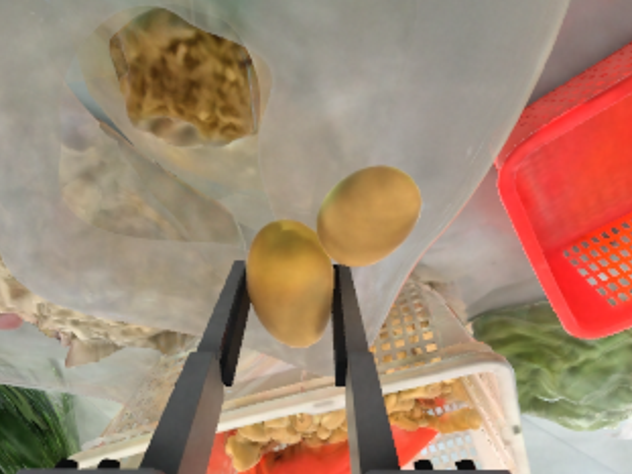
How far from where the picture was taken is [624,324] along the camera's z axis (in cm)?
32.0

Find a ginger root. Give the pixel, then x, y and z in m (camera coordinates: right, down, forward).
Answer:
(444, 424), at (0.195, 0.285, 0.511)

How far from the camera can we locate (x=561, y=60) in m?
0.293

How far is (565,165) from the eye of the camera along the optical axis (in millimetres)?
341

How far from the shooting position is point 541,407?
1.427ft

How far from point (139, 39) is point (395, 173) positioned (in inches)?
10.85

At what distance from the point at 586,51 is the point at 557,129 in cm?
12.9

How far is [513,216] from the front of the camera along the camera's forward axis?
261 millimetres

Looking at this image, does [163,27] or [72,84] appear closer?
[163,27]

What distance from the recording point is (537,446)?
0.674 metres

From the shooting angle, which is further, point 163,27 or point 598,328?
point 598,328

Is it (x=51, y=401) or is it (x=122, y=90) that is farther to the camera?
(x=51, y=401)

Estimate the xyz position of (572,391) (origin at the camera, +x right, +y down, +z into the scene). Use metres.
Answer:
(0.298, 0.180, 0.392)

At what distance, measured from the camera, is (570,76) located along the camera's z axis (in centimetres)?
30.1

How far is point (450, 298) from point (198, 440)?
0.424 metres

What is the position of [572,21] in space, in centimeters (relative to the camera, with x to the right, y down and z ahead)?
(21.2, -17.8, 27.8)

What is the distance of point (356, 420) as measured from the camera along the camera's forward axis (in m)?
0.076

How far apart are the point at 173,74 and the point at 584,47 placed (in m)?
0.345

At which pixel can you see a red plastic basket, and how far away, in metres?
(582, 141), 0.328 metres
